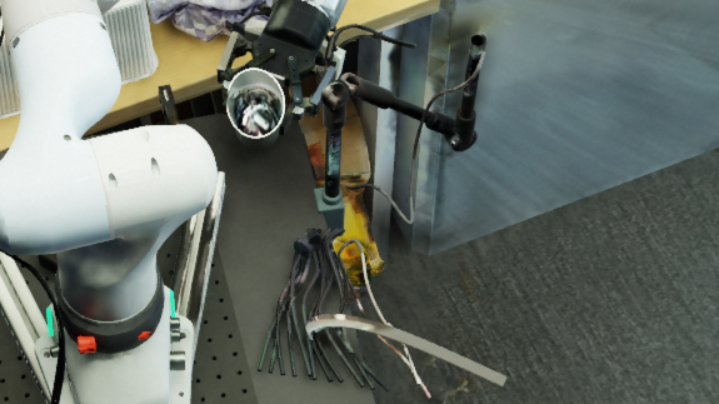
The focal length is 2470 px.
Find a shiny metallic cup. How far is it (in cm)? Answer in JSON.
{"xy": [245, 114], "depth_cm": 309.8}
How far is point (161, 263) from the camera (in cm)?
304.9
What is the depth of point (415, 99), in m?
3.702
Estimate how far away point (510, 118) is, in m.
3.753
